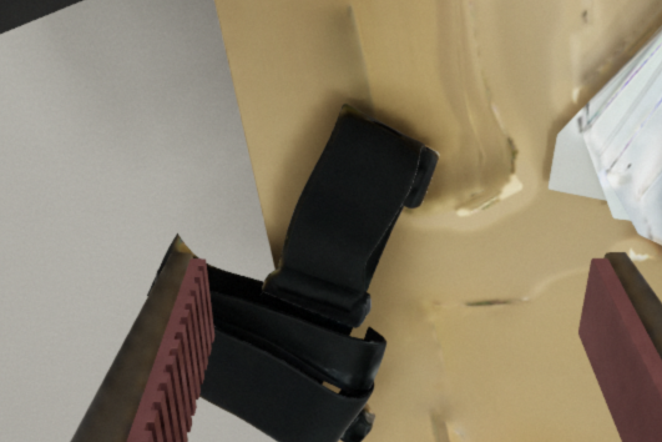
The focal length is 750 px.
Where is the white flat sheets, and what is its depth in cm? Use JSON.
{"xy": [605, 156], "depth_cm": 29.7}
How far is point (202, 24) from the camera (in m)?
1.035
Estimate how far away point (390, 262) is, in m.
0.334
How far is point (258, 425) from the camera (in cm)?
31.9
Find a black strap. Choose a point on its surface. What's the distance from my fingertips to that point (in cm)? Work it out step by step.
Where the fingertips would meet: pixel (395, 264), depth ≈ 16.2 cm
Black strap: pixel (313, 281), depth ≈ 30.4 cm
Ahead = object depth − fingertip depth = 30.4 − 16.2 = 14.2 cm
Right of the fingertips ≈ -2.6 cm
Down from the fingertips ≈ 2.0 cm
Distance = √(ahead² + right² + down²) = √(14.2² + (-2.6)² + 2.0²) = 14.6 cm
